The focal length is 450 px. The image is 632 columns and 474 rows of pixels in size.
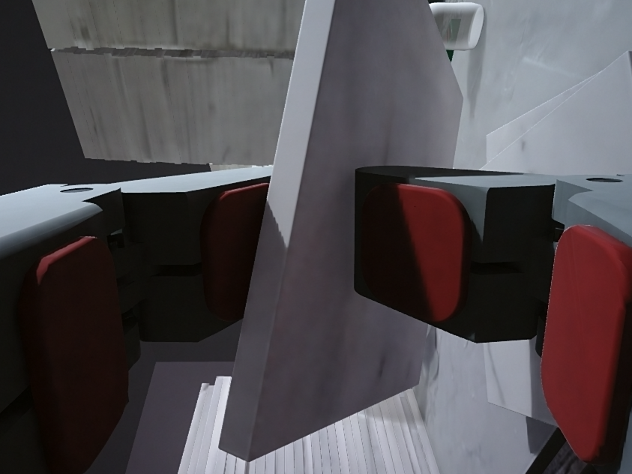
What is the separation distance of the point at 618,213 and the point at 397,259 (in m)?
0.052

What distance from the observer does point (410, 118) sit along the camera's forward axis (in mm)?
168

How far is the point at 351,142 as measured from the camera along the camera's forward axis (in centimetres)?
12.4

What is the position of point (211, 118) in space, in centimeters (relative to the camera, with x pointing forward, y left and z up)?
(61.1, 14.4, 16.1)

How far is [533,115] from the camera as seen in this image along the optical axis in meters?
0.261

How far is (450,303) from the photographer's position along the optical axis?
0.099 meters

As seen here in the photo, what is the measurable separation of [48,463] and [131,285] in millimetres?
42

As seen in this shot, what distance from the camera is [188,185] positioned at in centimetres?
10.0

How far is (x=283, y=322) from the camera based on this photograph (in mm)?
103

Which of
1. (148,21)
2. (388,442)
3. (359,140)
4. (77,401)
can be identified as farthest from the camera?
(148,21)

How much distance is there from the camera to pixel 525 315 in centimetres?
9.9

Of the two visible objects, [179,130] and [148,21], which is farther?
[179,130]

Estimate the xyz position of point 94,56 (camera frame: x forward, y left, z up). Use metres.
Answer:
(0.549, 0.275, 0.224)

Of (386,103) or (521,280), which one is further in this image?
(386,103)

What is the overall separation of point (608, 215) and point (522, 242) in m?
0.032

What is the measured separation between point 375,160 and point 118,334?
3.76 inches

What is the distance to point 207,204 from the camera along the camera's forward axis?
0.097 m
